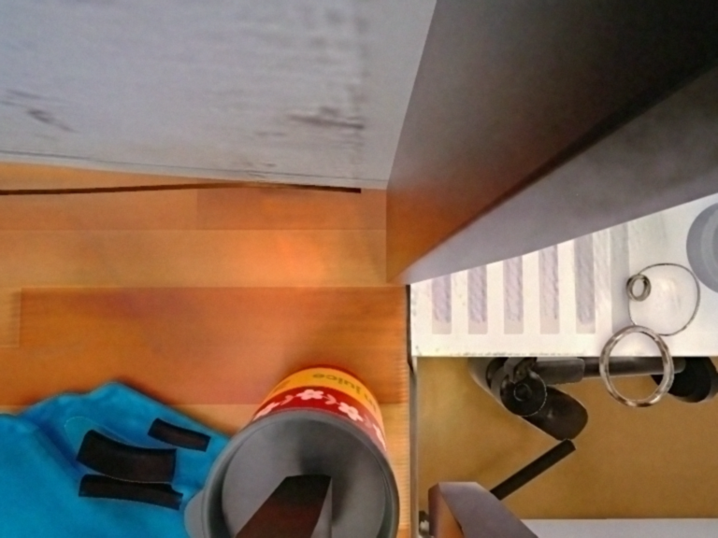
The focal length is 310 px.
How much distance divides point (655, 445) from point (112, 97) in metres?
0.397

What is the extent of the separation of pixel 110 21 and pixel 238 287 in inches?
4.43

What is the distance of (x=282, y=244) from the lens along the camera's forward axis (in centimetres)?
15.7

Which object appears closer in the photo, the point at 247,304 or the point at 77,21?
the point at 77,21

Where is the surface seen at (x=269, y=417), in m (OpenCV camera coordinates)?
(-0.028, 0.047, 0.096)

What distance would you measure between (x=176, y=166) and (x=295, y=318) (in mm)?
91

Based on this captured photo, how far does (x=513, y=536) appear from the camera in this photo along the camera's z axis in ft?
0.238

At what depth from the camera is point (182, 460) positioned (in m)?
0.144

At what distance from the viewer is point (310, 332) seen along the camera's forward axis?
0.510 ft

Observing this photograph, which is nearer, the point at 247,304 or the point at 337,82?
the point at 337,82

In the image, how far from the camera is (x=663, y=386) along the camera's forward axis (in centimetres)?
15.2

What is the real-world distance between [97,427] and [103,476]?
22 mm

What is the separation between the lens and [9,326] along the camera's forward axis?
0.155 meters

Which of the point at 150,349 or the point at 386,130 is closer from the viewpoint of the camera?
the point at 386,130

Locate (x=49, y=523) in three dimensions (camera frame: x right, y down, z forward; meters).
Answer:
(-0.141, 0.116, 0.140)

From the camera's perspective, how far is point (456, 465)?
9.68 inches

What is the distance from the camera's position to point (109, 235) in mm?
157
